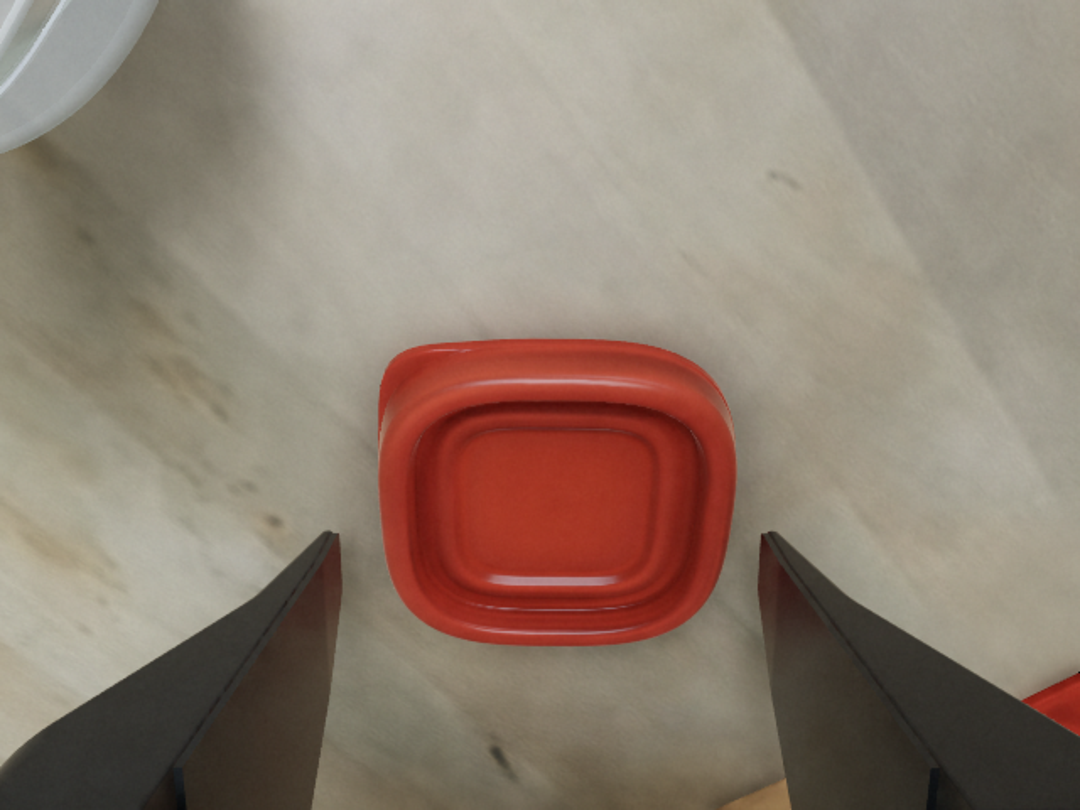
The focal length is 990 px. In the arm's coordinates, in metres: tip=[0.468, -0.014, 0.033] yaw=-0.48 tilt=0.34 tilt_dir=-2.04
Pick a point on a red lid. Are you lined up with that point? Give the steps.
Red lid: at (527, 476)
Where the gripper would land: (549, 505)
Error right in the image: about -0.005 m
Error up in the image: about 0.007 m
Image right, in the arm's axes = (cos(yaw), sin(yaw)) = (cos(-0.48), sin(-0.48)) = (0.887, -0.462)
Image up, in the arm's axes = (-sin(yaw), cos(yaw)) = (0.462, 0.887)
Move = error right * image right + error up * image up = -0.005 * (0.887, -0.462) + 0.007 * (0.462, 0.887) = (-0.001, 0.009) m
New position = tip + move = (0.468, -0.014) + (-0.001, 0.009) = (0.467, -0.005) m
Distance to move = sqrt((-0.001)^2 + 0.009^2) = 0.009 m
Lined up (within 0.02 m)? 0.009 < 0.02, so yes
